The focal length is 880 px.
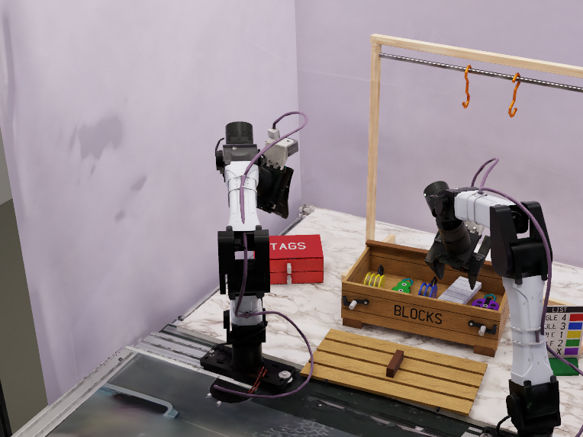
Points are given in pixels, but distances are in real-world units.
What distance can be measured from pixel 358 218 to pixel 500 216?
100.8 centimetres

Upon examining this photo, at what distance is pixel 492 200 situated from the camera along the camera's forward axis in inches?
64.04

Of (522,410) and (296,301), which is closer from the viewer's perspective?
(522,410)

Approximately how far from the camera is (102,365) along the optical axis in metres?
1.925

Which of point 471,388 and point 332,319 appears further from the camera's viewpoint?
point 332,319

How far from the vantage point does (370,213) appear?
222.9 centimetres

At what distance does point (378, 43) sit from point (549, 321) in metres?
0.737

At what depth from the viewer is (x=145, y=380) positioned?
1.860 m

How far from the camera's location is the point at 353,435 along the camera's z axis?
169.7 centimetres

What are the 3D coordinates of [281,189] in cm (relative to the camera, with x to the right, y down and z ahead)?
(-2.1, -6.1, 184.7)

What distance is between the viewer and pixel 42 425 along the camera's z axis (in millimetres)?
1740

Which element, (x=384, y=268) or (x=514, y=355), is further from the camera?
(x=384, y=268)

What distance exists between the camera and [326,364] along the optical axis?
187.4 cm

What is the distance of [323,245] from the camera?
238.3 centimetres

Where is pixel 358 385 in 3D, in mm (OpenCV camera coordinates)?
(137, 343, 1806)

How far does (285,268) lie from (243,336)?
0.374m

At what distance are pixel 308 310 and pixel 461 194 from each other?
1.786 feet

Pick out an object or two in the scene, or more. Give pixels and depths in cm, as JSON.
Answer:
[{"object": "lid", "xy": [437, 384], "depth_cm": 180.4}]
